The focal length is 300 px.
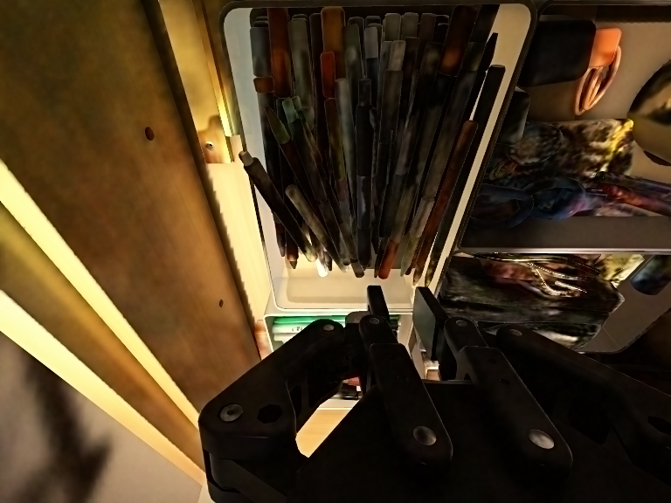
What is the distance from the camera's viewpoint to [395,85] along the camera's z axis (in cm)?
17.1

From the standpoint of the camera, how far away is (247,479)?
71 mm

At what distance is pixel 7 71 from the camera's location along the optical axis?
0.105 metres

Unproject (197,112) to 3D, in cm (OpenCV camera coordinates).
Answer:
(-9.6, -9.7, 20.9)

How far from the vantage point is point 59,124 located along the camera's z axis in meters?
0.125

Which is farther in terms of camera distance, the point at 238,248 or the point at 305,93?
the point at 238,248

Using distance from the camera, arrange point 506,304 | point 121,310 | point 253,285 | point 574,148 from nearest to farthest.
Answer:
point 121,310 < point 574,148 < point 506,304 < point 253,285

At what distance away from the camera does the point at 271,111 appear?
0.170 meters

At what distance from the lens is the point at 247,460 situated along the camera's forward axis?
0.072 metres

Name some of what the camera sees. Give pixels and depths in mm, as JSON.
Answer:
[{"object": "loose pen", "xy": [439, 152], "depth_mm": 191}, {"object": "dark pen", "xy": [492, 87], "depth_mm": 162}]

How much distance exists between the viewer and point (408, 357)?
91 millimetres

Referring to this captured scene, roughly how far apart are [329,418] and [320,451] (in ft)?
1.535

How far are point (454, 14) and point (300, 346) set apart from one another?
17.6 cm

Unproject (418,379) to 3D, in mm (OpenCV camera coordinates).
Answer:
(23, 35, 82)

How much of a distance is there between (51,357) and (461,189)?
25.1 cm

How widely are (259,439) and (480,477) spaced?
0.160 feet

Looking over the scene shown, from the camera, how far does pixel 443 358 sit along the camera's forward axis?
0.407 feet

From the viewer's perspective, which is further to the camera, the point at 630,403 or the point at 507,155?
the point at 507,155
